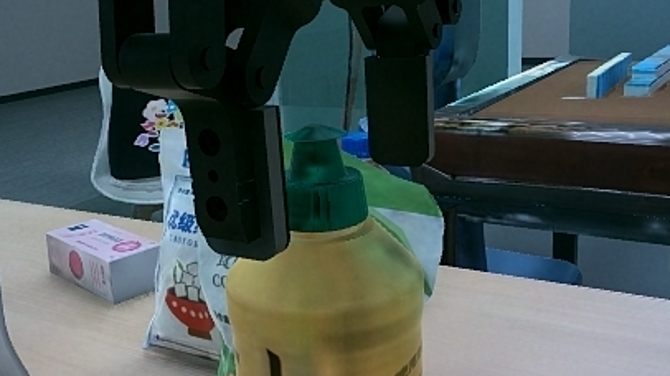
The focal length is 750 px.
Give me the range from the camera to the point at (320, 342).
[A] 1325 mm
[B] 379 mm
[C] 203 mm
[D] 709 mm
C
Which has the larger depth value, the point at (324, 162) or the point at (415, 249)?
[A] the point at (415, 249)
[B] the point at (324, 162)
A
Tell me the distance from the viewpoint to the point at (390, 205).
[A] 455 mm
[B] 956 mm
A
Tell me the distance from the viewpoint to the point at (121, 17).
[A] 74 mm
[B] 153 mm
B
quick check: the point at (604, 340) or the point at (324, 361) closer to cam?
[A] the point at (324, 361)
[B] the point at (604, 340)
A
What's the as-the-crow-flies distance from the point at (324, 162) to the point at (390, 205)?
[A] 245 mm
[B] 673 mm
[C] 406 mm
A
